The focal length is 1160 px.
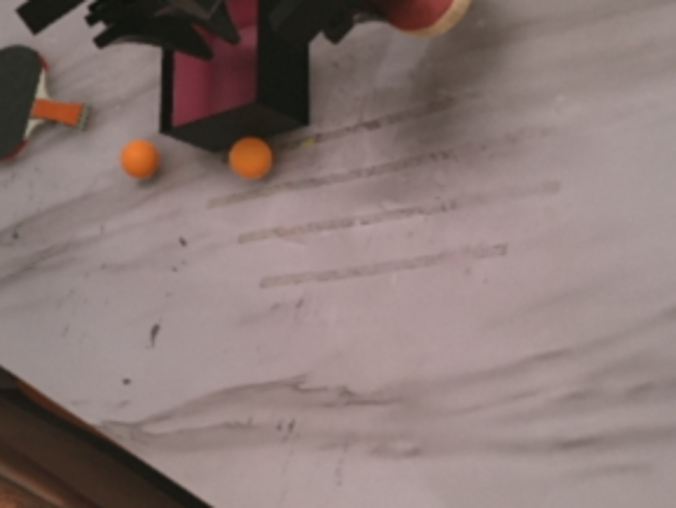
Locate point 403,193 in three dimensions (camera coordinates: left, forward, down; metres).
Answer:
(-0.057, 1.007, -0.053)

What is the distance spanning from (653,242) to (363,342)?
10.43 inches

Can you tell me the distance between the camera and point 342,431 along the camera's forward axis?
0.992 meters

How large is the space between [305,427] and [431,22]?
368 mm

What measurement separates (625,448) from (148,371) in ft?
1.650

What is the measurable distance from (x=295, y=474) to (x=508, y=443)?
20.9 cm

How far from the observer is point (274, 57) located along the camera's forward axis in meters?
1.064

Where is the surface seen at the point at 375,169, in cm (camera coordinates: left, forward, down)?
(-3.3, 103.1, -7.5)

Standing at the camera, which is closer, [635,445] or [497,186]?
[635,445]

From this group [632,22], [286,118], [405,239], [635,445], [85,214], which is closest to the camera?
[635,445]

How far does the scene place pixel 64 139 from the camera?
1.315 metres

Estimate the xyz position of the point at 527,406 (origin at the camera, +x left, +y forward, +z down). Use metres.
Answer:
(-0.144, 0.893, 0.116)

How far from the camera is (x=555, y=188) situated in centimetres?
91.9

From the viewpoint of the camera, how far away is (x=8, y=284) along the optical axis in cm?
132.1

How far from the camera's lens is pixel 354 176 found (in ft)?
3.426

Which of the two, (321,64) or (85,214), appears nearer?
(321,64)

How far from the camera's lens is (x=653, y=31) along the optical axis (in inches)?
35.30

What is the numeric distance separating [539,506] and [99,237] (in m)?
0.587

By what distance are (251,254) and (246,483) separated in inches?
8.44

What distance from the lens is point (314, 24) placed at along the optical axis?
765 millimetres

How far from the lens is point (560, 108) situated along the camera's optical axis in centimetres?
93.1

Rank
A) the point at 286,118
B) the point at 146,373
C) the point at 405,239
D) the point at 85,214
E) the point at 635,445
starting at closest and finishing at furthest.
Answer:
the point at 635,445, the point at 405,239, the point at 286,118, the point at 146,373, the point at 85,214

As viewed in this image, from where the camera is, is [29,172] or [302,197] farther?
[29,172]
